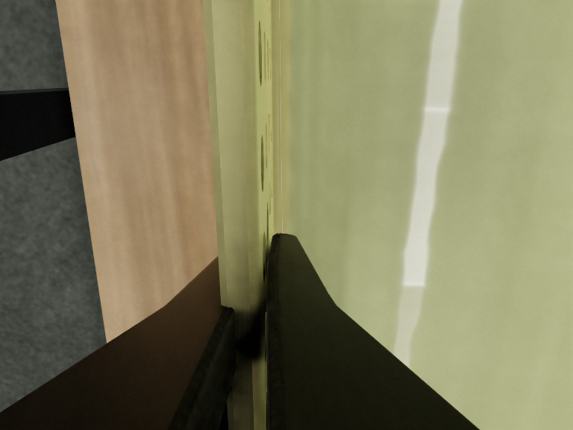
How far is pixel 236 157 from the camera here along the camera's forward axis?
0.150ft

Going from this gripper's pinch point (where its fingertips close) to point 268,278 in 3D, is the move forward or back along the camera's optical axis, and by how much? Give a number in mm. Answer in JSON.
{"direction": "back", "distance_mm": 28}

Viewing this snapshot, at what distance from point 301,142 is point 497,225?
0.07 m

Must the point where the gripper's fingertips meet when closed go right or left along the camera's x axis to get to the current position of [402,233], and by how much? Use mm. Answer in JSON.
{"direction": "right", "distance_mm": 43}

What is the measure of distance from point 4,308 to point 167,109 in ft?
2.97

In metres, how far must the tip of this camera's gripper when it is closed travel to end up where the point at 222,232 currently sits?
0.04

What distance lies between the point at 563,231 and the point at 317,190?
8.5cm

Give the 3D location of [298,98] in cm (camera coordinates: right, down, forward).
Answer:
(0.3, -3.4, 12.0)

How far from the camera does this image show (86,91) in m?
0.15

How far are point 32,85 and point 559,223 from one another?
817mm

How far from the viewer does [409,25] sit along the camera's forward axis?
11.6 centimetres

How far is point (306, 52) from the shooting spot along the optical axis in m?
0.12

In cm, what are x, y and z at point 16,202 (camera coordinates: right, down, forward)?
(-50.7, -2.3, 77.9)

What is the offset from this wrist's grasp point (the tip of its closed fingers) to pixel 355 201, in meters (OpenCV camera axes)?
(0.026, -0.014, 0.043)

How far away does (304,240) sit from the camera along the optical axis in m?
0.14

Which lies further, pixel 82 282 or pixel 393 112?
pixel 82 282

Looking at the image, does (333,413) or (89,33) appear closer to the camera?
(333,413)

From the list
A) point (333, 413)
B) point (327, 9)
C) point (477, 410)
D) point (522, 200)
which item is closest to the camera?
point (333, 413)

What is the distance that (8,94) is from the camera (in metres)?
0.29

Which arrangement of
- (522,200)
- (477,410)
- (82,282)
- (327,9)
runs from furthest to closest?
(82,282)
(477,410)
(522,200)
(327,9)

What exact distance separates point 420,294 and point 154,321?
0.12 metres

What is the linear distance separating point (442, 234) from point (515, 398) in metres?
0.08

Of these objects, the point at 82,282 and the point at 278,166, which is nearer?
the point at 278,166

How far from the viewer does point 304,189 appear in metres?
0.13

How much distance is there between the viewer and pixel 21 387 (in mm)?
906

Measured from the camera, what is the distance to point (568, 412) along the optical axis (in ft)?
0.55

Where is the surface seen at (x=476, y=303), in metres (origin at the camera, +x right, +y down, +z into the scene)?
(0.067, 0.031, 0.147)
